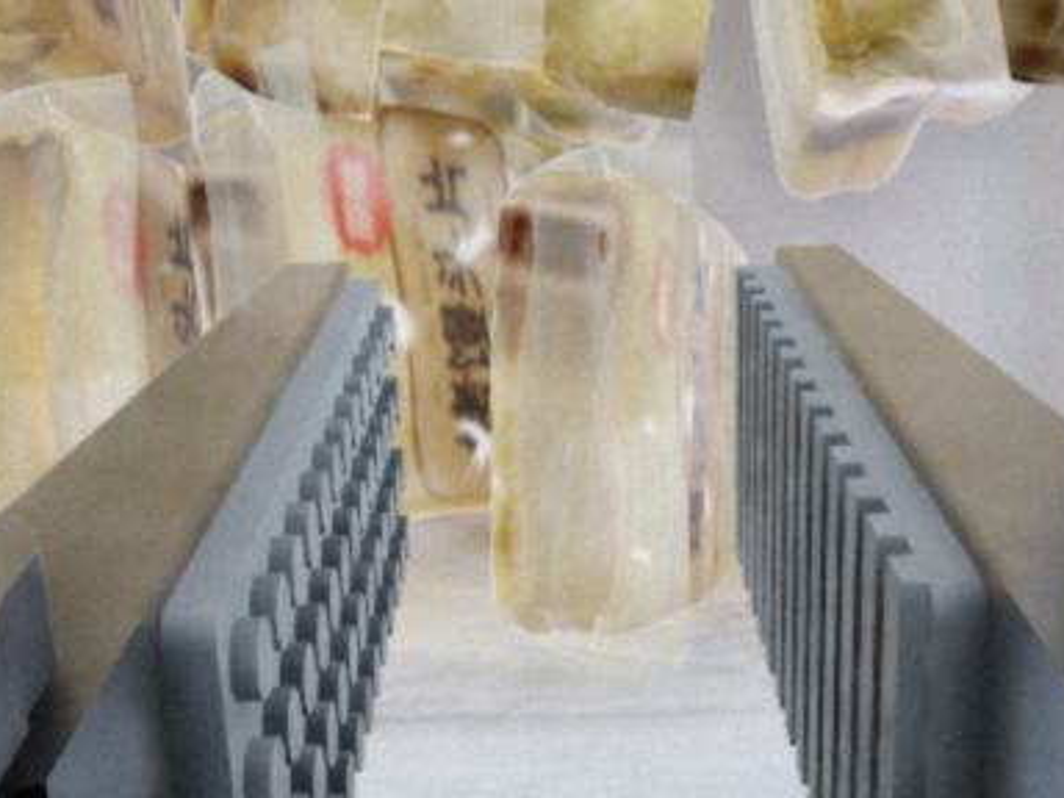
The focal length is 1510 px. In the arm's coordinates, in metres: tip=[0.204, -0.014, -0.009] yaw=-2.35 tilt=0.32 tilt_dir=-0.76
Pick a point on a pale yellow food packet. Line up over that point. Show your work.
Pale yellow food packet: pixel (613, 281)
Spot straight below the gripper: (573, 422)
Gap right in the image ≈ 0.005 m
Gap up in the image ≈ 0.015 m
Image right, in the arm's axes = (cos(yaw), sin(yaw)) = (cos(-2.35), sin(-2.35)) = (-0.703, -0.711)
Image up, in the arm's axes = (-sin(yaw), cos(yaw)) = (0.711, -0.703)
Move = gap right · image right + gap up · image up = 0.005 · (-0.703, -0.711) + 0.015 · (0.711, -0.703) = (0.007, -0.014) m
Target = tip + move = (0.204, -0.014) + (0.007, -0.014) = (0.211, -0.028) m
Distance to move = √(0.007² + (-0.014)²) = 0.016 m
Lined up already (within 0.02 m)? 0.016 < 0.02, so yes
